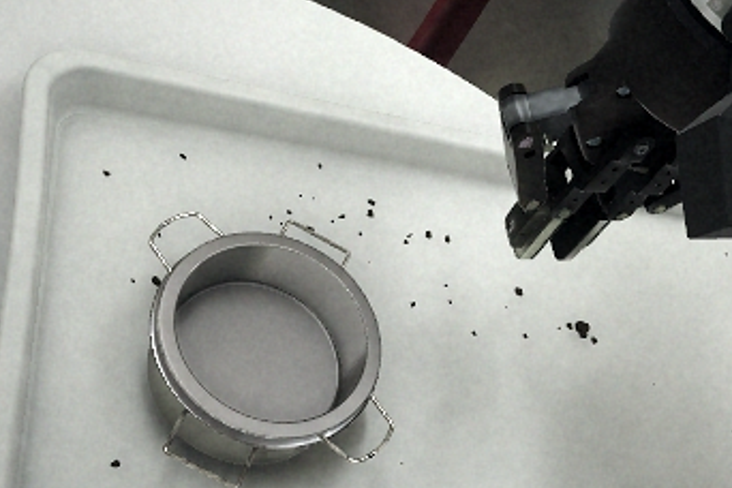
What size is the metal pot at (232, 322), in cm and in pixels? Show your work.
Physical size ≈ 9.8 cm
Edges: (158, 303), (380, 367)
Apparent size = √((380 - 158)² + (367 - 303)²) = 231 px
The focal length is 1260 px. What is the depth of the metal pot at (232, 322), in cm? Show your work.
Depth = focal length · physical size / apparent size = 1260 · 9.8 / 231 = 53.5 cm
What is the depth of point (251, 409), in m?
0.540
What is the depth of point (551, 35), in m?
1.970
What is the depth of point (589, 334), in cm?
67.0
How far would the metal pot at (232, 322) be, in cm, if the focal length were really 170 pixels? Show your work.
Depth = focal length · physical size / apparent size = 170 · 9.8 / 231 = 7.2 cm
